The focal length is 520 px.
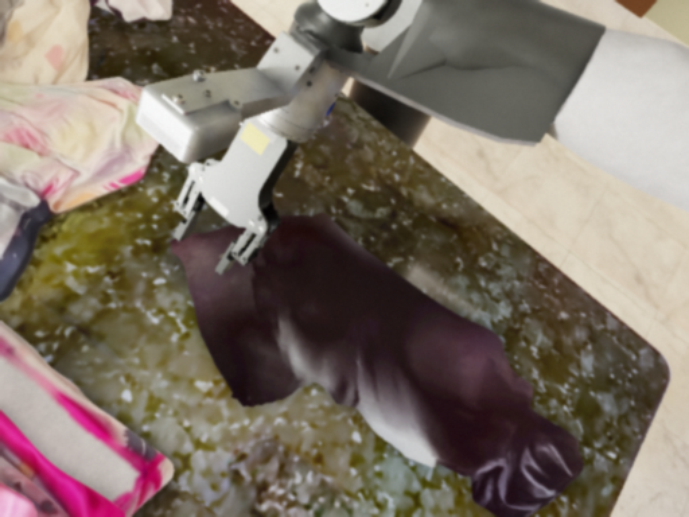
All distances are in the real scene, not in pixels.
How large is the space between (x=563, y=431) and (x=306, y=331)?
0.940 feet

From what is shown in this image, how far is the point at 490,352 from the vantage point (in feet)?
1.79

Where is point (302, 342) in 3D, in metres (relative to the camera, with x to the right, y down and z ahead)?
(-0.041, 0.081, 0.502)

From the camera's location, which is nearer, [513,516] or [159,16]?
[513,516]

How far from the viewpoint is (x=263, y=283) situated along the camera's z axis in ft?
1.70

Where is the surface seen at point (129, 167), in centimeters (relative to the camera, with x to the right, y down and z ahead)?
(-22.6, -9.5, 54.9)

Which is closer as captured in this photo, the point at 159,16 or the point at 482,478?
the point at 482,478

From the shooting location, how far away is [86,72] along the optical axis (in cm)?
58.3

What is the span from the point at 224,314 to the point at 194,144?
0.24m

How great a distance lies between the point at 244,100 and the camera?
31.6 centimetres

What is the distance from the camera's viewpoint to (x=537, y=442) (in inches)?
20.43

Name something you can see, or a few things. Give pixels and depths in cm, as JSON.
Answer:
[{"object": "dark garment", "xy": [438, 414], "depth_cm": 50.8}]

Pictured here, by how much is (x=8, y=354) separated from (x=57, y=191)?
0.17m

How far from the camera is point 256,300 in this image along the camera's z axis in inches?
20.14

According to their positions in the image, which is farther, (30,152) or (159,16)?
(159,16)

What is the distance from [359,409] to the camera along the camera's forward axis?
50.6cm

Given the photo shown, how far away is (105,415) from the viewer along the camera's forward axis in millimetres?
434

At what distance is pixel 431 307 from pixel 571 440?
0.632 feet
